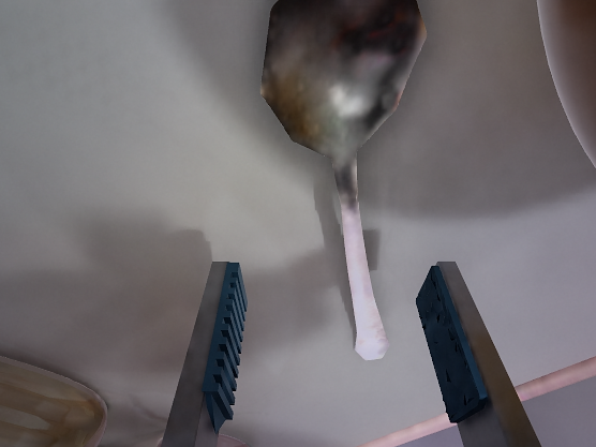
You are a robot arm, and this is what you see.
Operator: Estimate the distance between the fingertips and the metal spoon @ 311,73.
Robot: The metal spoon @ 311,73 is located 6.8 cm from the end effector's fingertips.
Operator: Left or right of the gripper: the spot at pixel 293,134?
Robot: Relative to the gripper, the spot at pixel 293,134 is on the left.
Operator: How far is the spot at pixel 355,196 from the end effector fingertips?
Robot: The distance from the fingertips to the spot at pixel 355,196 is 3.2 cm.
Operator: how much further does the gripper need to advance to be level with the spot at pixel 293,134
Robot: The spot at pixel 293,134 lies ahead of the gripper tips, along the gripper axis, by 2.5 cm.
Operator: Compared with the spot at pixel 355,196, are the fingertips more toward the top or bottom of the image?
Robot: The fingertips are nearer the bottom of the image than the spot at pixel 355,196.
